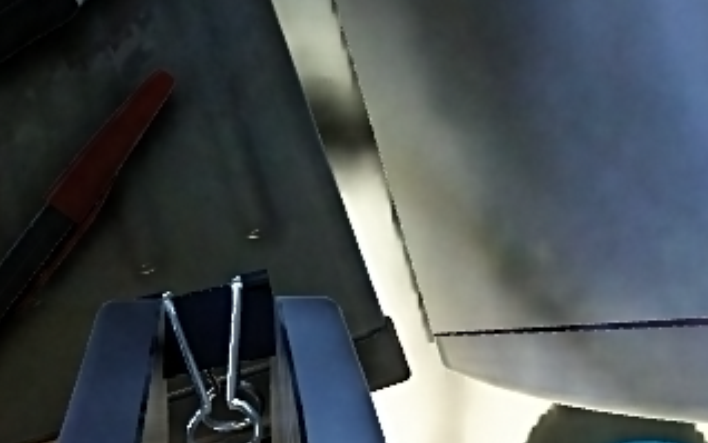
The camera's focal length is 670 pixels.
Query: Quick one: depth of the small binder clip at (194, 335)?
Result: roughly 0.071 m
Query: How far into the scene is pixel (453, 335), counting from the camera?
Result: roughly 0.366 m
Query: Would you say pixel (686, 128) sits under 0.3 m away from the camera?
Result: yes
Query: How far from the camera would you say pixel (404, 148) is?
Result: roughly 0.366 m
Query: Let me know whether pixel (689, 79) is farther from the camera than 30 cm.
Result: no
